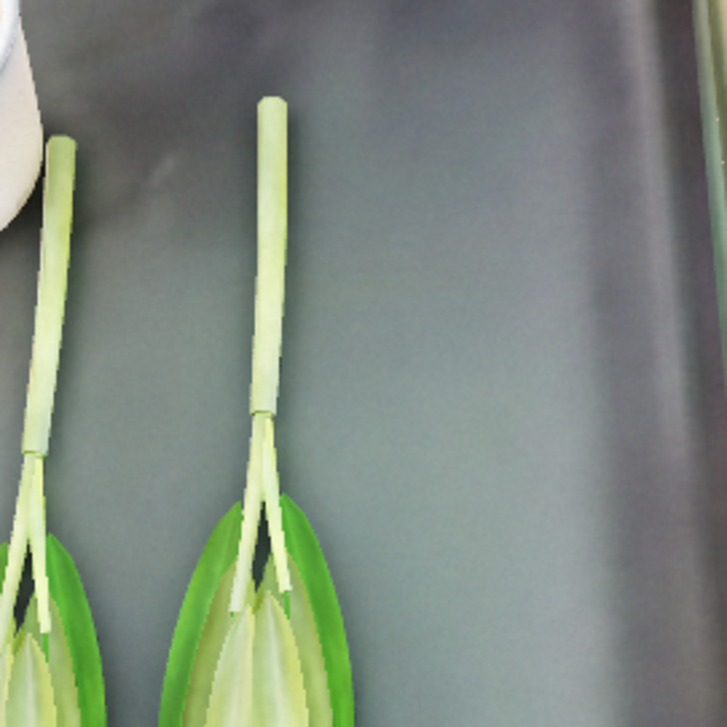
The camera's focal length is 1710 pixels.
(1) How far is the spot at pixel (540,688) from me, looking through this camera?
(A) 94.8 centimetres (B) 40.7 centimetres (C) 62.1 centimetres
Solution: (B) 40.7 centimetres
(2) I need to know: is the green stalk at (266,325) over 20 centimetres from the camera?
(A) Yes (B) No
Solution: (A) Yes
(3) The spot at pixel (580,210) — depth?
(A) 6.0 centimetres (B) 23.1 centimetres (C) 11.8 centimetres (D) 45.2 centimetres
Solution: (D) 45.2 centimetres
